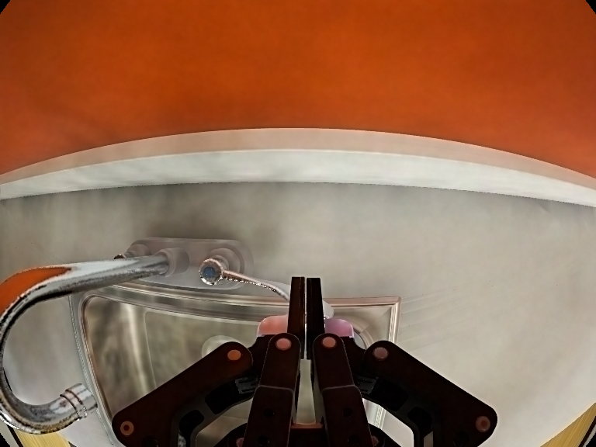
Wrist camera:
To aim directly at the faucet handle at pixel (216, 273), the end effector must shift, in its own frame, down.
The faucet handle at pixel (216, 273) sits 10.1 centimeters from the gripper's fingertips.
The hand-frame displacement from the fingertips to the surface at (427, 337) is 15.5 centimeters to the right, 14.8 centimeters down and 6.5 centimeters forward.
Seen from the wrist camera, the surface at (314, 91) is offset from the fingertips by 0.5 centimeters to the right.
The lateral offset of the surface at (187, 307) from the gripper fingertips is 13.3 centimeters to the left.
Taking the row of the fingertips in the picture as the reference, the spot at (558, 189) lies above it.
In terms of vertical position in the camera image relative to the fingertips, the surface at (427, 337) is further down.
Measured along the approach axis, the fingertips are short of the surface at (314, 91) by 3.7 centimeters.
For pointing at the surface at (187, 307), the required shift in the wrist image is down.
